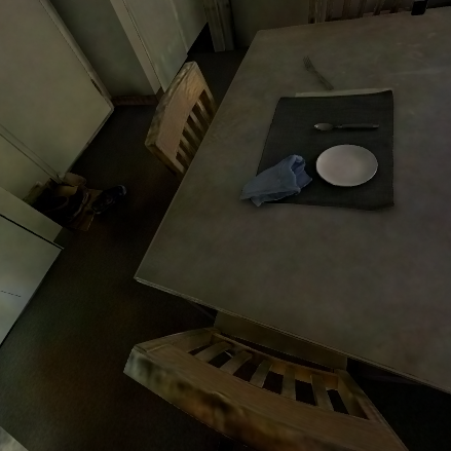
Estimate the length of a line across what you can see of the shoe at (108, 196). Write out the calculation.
Real size ≈ 28.6 cm
Edge pixels: (92, 208), (124, 186)
Size in pixels = √((124 - 92)² + (208 - 186)²) = 39 px
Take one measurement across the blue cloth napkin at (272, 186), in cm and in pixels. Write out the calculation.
Real size ≈ 16.4 cm
Edge pixels: (251, 199), (304, 169)
Size in pixels = √((304 - 251)² + (199 - 169)²) = 61 px
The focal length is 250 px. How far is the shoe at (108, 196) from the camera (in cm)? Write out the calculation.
Depth = focal length × real size / size in pixels = 250 × 28.6 / 39 = 183.3 cm
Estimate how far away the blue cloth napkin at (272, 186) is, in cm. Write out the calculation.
Depth = focal length × real size / size in pixels = 250 × 16.4 / 61 = 67.2 cm
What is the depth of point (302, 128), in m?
0.764
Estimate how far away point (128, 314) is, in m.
1.441
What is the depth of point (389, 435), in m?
0.344
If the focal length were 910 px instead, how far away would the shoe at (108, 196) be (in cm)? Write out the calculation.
Depth = focal length × real size / size in pixels = 910 × 28.6 / 39 = 667.3 cm
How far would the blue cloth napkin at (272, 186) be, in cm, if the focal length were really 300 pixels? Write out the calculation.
Depth = focal length × real size / size in pixels = 300 × 16.4 / 61 = 80.7 cm
